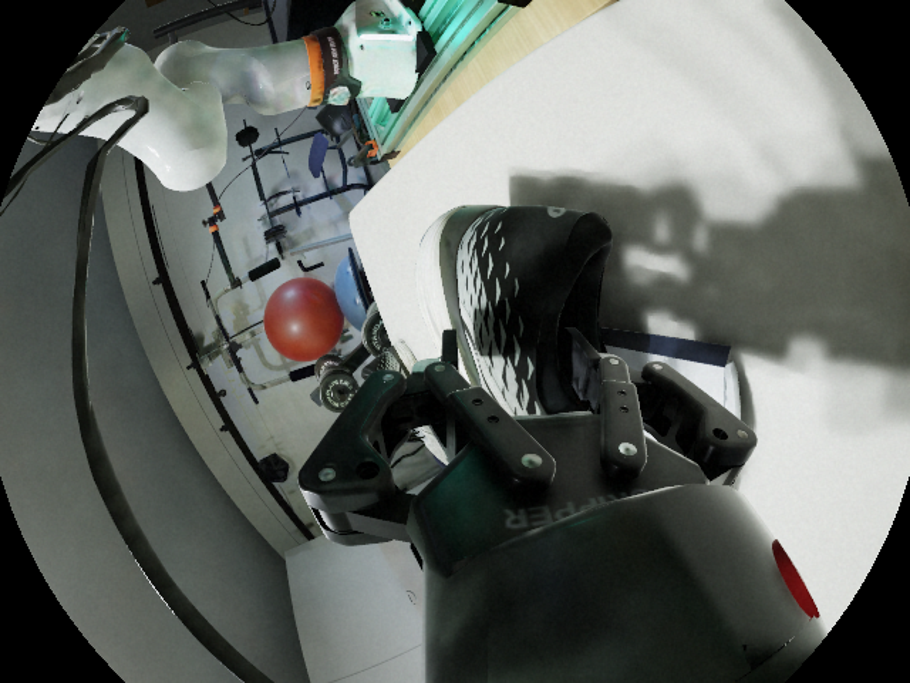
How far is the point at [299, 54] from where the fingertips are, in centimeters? 44.6 cm.
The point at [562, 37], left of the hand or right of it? Right.
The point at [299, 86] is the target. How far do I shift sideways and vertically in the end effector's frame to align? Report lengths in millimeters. Left 227 mm, up 248 mm.
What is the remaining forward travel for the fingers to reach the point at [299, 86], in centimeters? 26.5 cm.
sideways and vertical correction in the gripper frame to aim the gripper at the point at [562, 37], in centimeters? Right 3.1 cm, up 17.4 cm.
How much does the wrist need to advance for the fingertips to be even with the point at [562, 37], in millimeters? 23 mm.
